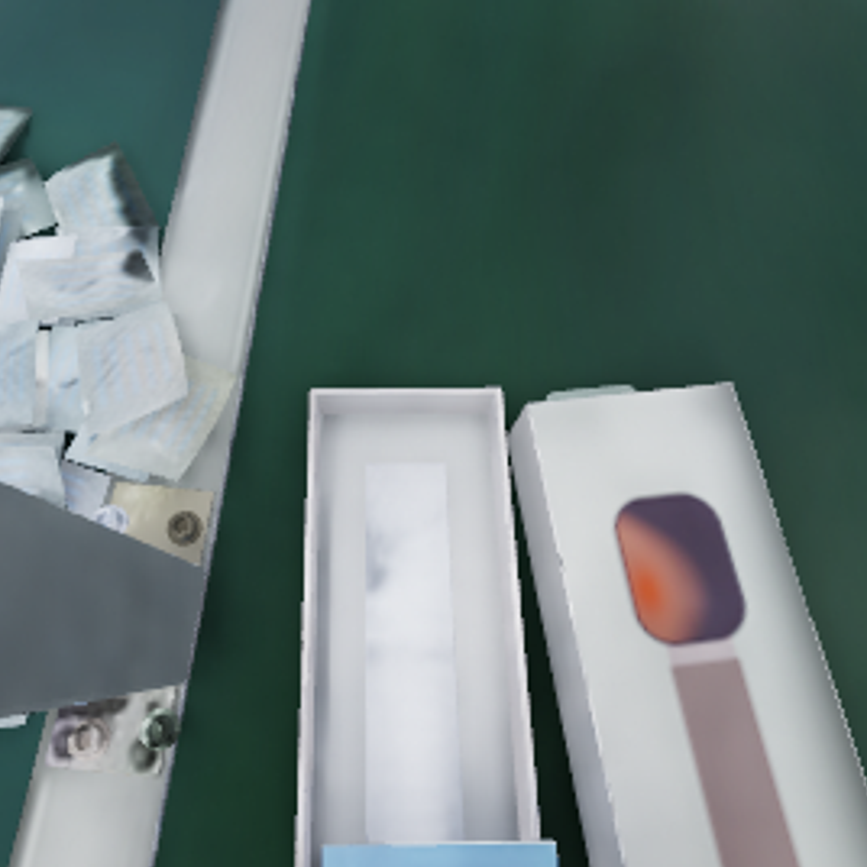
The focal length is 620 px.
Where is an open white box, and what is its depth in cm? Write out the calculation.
Pixel: (460, 723)
Edges: (300, 661), (524, 661)
Size in the image = 524 − 300 = 224 px
Real size ≈ 6.9 cm
Distance from the camera = focal length × real size / size in the image = 620 × 6.9 / 224 = 19.1 cm
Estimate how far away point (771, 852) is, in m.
0.170
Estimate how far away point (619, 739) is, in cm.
17.9
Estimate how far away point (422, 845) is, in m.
0.152
